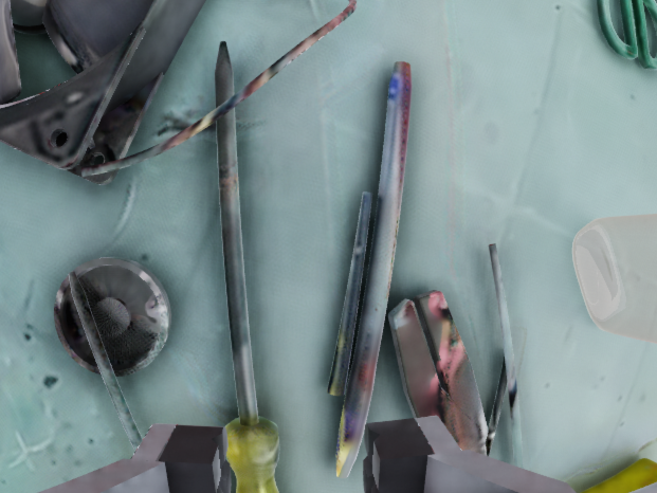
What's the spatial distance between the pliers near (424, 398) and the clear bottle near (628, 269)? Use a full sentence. The 3D distance between the pliers near (424, 398) and the clear bottle near (628, 269) comes to 83 millimetres.
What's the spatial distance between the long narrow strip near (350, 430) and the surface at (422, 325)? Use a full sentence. The 3D distance between the long narrow strip near (350, 430) and the surface at (422, 325) comes to 42 millimetres.
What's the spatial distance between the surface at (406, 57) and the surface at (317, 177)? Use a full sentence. The 3D distance between the surface at (406, 57) and the surface at (317, 177) comes to 55 millimetres.
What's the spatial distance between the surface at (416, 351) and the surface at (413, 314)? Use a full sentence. The 3D distance between the surface at (416, 351) and the surface at (413, 314) comes to 12 millimetres.
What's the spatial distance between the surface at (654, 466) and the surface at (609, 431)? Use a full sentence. The 3D distance between the surface at (654, 466) and the surface at (609, 431) comes to 35 millimetres.
